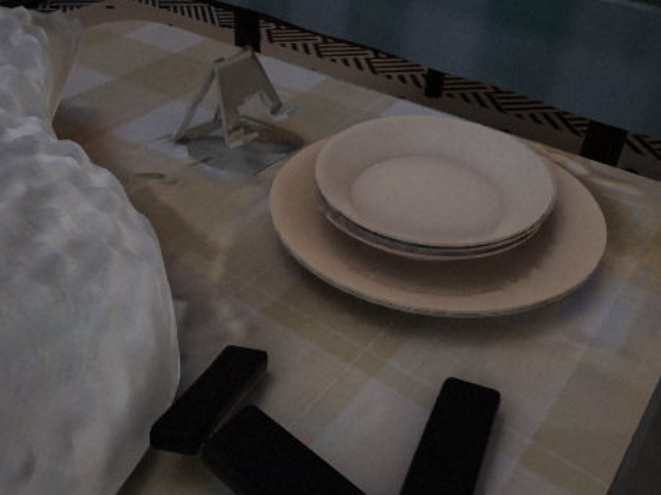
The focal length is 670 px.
Please compare the grey stand at (x=236, y=78) and the black block at (x=451, y=472) and say which is nearer to the camera. Answer in a sentence.
Checking the grey stand at (x=236, y=78) against the black block at (x=451, y=472), the one with less depth is the black block.

distance from camera to the small white plate at (x=451, y=163), in cm? Answer in a sentence.
From where the picture was taken, the small white plate at (x=451, y=163) is about 45.1 cm away.

Would you say point (x=85, y=248) is behind point (x=41, y=55), depth-wise, from the camera's view?
No.

hey which is further back, point (x=352, y=287) or point (x=578, y=200)
Answer in a sentence.
Of point (x=352, y=287) and point (x=578, y=200), the more distant from the viewpoint is point (x=578, y=200).

